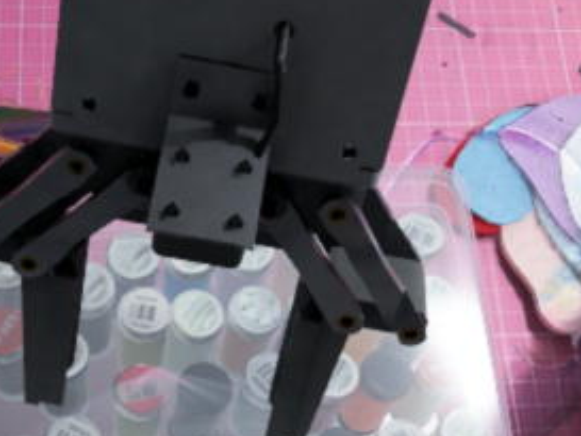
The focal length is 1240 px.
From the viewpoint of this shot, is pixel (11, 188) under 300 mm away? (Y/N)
N
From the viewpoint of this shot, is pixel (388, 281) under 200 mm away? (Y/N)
N
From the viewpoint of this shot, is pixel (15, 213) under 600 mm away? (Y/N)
Y
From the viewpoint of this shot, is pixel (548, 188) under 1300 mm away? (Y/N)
Y
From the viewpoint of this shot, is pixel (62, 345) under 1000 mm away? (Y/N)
Y
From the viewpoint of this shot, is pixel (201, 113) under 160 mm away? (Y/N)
N
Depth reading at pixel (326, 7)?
302 mm
